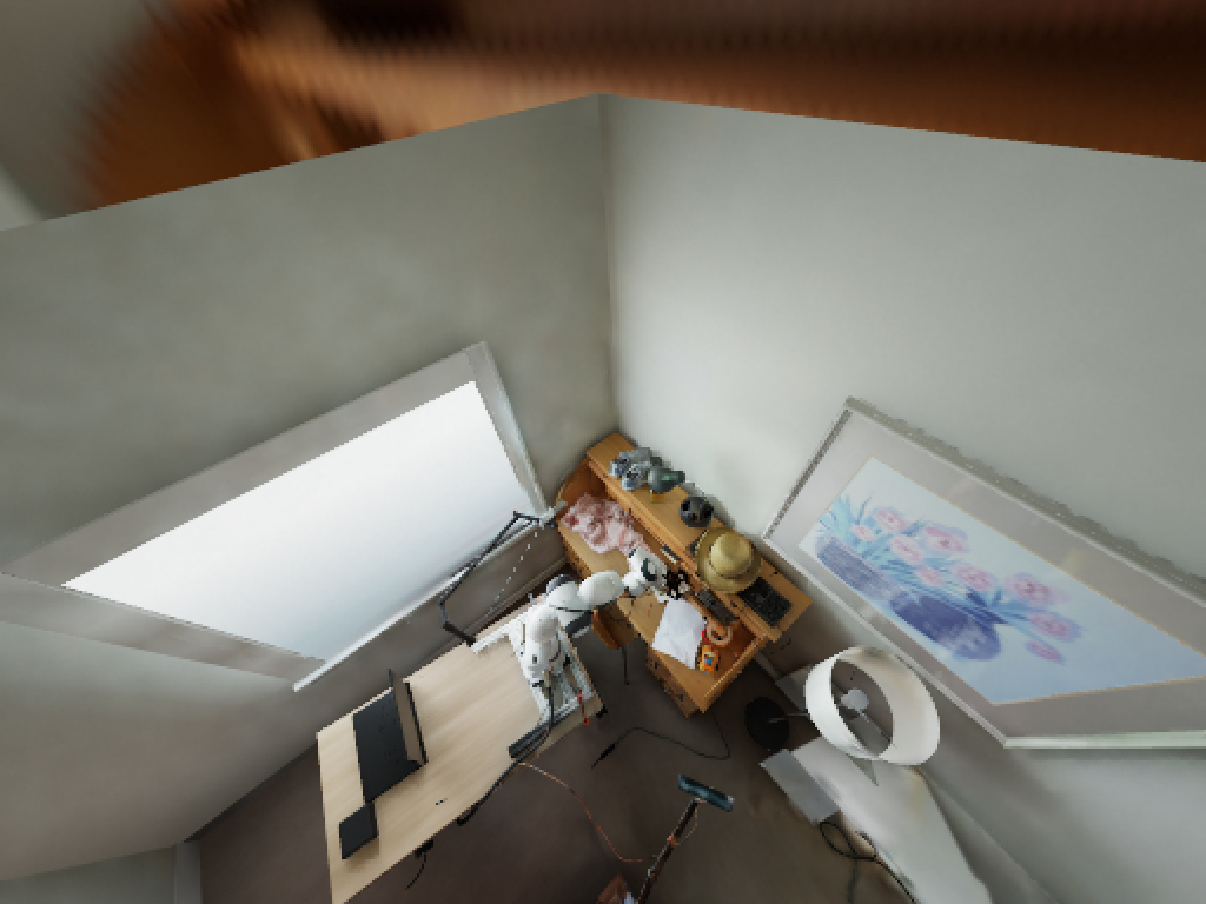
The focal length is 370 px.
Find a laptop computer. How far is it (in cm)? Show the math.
Location: (385, 761)
Endpoints: (356, 739), (421, 729)
Apparent size = √((421 − 356)² + (739 − 729)²) = 66 px
True size ≈ 29.9 cm
Depth = focal length × true size / apparent size = 370 × 29.9 / 66 = 167.6 cm
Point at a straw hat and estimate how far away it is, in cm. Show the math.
Location: (740, 566)
Endpoints: (714, 588), (741, 534)
Apparent size = √((741 − 714)² + (588 − 534)²) = 60 px
True size ≈ 25.8 cm
Depth = focal length × true size / apparent size = 370 × 25.8 / 60 = 159.1 cm
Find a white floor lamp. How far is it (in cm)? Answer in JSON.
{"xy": [910, 714], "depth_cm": 129.8}
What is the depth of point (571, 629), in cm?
128.0
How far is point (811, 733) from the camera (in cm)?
215.0
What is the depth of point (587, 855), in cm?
190.9
